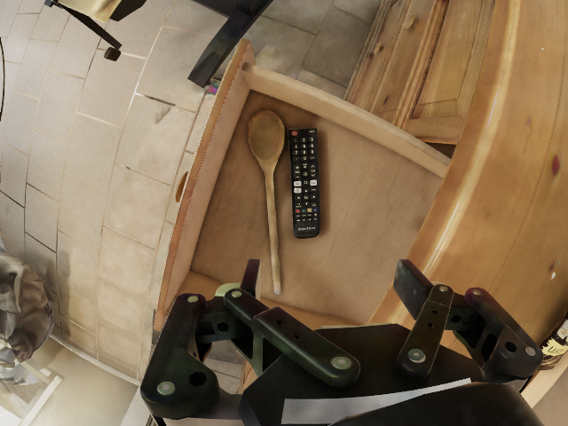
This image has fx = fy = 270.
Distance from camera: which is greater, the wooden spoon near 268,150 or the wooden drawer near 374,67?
the wooden drawer
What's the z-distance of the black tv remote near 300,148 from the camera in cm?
approx. 38.3 cm
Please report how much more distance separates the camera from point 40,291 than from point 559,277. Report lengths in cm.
approx. 72.6 cm
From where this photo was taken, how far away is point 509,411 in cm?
approx. 2.5 cm
